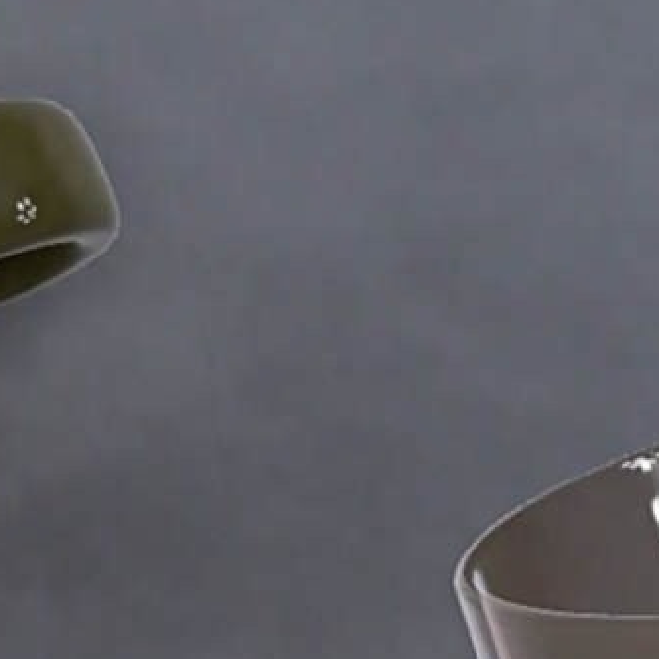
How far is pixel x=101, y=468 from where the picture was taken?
21.1 centimetres
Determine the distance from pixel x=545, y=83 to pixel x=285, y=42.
4.2 centimetres
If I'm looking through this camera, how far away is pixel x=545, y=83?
23.0 centimetres
